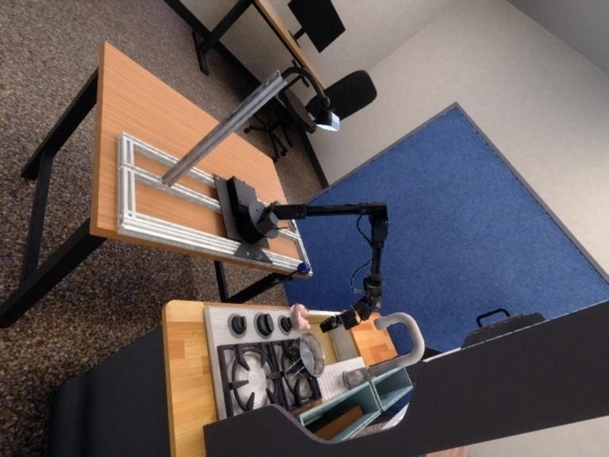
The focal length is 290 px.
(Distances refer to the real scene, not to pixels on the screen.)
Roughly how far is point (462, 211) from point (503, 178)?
0.211m

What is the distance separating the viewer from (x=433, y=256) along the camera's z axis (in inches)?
52.26

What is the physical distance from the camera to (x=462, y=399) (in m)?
0.267

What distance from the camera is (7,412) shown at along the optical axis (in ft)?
2.069

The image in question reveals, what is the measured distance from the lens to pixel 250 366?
531 mm

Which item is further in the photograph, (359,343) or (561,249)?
(561,249)

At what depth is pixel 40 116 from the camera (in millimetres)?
1047

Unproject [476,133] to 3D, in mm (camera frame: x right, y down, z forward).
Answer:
(822, -454, 1366)

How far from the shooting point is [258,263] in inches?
29.50

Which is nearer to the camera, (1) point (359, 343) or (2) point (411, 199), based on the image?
(1) point (359, 343)

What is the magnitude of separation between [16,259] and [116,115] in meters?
0.534

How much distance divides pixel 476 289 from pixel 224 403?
44.70 inches

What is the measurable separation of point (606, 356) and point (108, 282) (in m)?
1.147

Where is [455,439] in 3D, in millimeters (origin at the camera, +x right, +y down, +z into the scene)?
(139, 194, 262)

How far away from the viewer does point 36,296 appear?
61.8 cm

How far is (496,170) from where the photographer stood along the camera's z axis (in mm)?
1277

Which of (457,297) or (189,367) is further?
(457,297)

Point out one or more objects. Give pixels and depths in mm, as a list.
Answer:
- silver metal pan (310,357): 672 mm
- pink stuffed pig (300,318): 720 mm
- stove knob (263,326): 608 mm
- dark panel (499,322): 804 mm
- faucet spout (419,343): 737 mm
